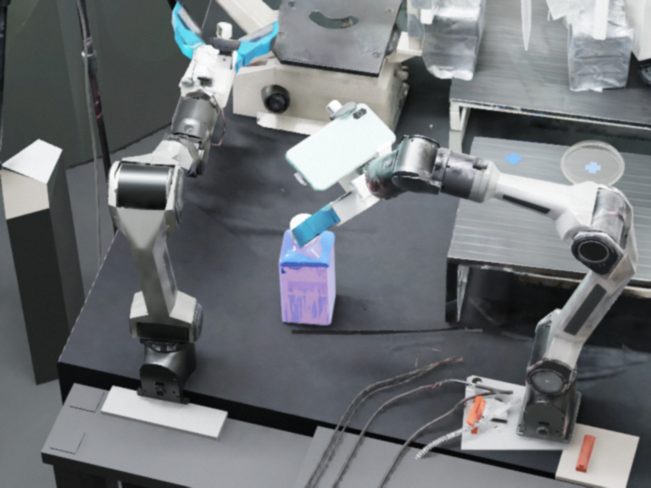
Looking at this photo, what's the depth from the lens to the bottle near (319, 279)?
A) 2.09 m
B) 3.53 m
B)
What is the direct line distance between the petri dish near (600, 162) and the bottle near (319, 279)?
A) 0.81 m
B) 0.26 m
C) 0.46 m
C)
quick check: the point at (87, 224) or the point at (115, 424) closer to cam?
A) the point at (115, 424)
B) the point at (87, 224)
A)
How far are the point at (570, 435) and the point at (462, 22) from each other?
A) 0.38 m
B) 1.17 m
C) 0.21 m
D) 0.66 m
D)
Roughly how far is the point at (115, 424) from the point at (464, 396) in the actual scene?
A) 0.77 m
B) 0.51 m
B)
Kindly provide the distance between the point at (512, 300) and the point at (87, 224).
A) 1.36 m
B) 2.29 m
A)
